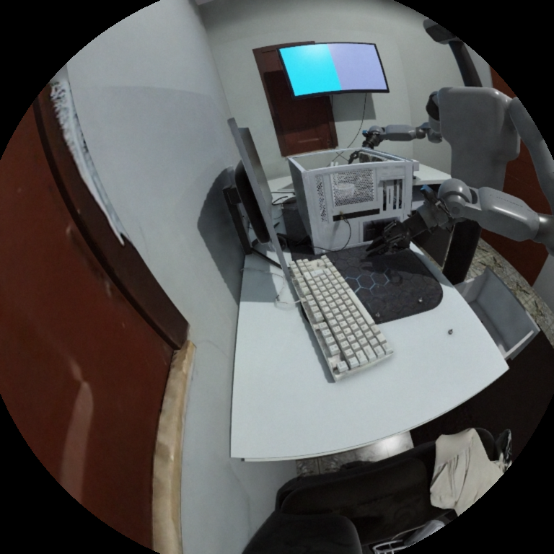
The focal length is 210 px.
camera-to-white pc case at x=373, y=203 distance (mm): 550
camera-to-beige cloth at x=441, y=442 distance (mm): 279
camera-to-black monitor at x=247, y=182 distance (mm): 446
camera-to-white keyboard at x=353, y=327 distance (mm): 388
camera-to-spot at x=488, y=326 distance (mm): 443
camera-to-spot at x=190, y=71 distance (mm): 441
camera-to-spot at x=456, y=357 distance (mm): 288
